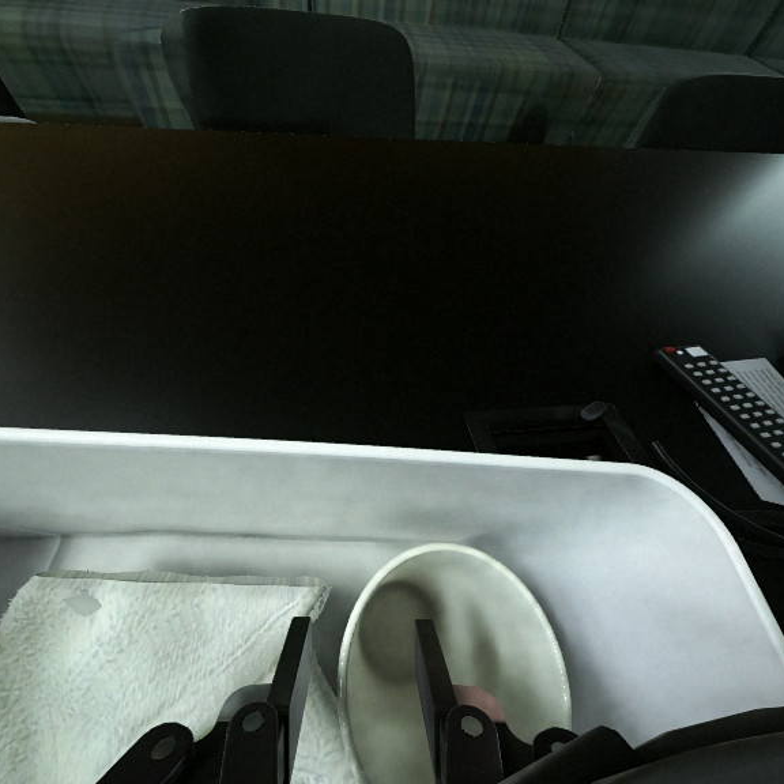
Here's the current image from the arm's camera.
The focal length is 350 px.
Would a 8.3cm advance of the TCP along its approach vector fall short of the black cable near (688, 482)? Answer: yep
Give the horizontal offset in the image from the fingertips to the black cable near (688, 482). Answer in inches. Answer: right by 10.1in
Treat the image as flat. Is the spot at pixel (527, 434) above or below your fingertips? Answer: above
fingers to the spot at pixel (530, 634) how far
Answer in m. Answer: 0.068m
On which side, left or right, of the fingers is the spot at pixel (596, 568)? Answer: right
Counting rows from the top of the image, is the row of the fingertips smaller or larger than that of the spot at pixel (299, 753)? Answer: smaller
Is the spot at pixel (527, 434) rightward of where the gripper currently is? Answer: yep
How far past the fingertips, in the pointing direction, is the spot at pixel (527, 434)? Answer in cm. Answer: 18.0cm
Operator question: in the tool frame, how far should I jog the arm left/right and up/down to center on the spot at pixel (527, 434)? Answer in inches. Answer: right by 5.8in / up by 2.3in
